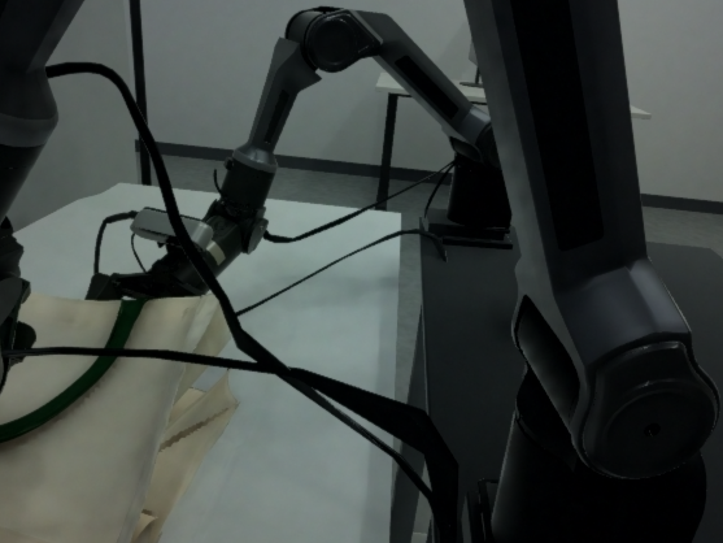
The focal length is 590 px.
1. Say how far the spot at pixel (16, 138) is from the spot at pixel (483, 439). In centimeters, please.
39.5 cm
2. whats closer to the camera the spot at pixel (16, 138) or the spot at pixel (483, 439)
the spot at pixel (16, 138)
3. What distance is the spot at pixel (92, 377) from the camera at in centimeters?
49.7 cm
4. quick q: the spot at pixel (386, 486) under 70 cm from the cam?
yes
5. What depth does the camera see the spot at pixel (630, 386) at in centimeters?
23.3 cm
6. Would you say the spot at pixel (558, 116) lies more than 50 cm from where the camera is?
no
